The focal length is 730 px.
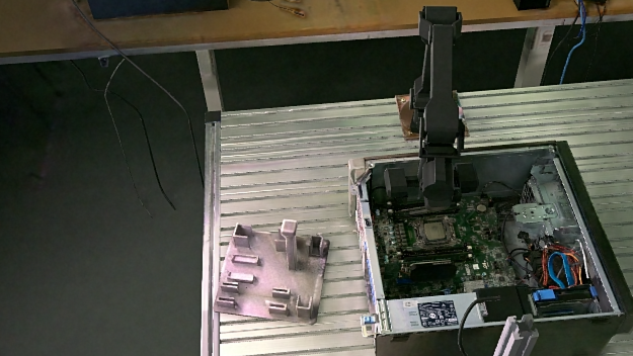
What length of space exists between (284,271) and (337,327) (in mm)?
172

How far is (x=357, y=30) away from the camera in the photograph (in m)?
2.16

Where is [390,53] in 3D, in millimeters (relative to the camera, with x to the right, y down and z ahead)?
(328, -555, 3220)

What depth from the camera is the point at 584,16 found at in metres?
2.13

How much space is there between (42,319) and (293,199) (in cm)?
120.3

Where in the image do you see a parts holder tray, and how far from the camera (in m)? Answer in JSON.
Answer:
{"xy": [275, 269], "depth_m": 1.540}

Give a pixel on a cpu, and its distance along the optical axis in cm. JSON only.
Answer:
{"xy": [438, 235], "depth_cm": 155.3}

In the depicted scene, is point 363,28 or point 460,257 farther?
point 363,28

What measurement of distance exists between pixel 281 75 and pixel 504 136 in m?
1.54

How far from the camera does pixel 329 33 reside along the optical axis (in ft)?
7.09

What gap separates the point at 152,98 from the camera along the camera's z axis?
10.113 ft

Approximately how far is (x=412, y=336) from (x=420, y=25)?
1.976 ft

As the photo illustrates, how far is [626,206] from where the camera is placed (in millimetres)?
1622

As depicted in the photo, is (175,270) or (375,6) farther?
(175,270)

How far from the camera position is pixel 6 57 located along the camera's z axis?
2147 mm

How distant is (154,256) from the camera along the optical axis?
2.55 metres

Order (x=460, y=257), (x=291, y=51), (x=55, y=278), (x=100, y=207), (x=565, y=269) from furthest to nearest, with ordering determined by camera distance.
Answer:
1. (x=291, y=51)
2. (x=100, y=207)
3. (x=55, y=278)
4. (x=460, y=257)
5. (x=565, y=269)

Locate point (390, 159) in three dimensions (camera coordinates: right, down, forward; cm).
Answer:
(15.4, -3.9, 151.1)

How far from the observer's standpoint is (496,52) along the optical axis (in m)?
3.20
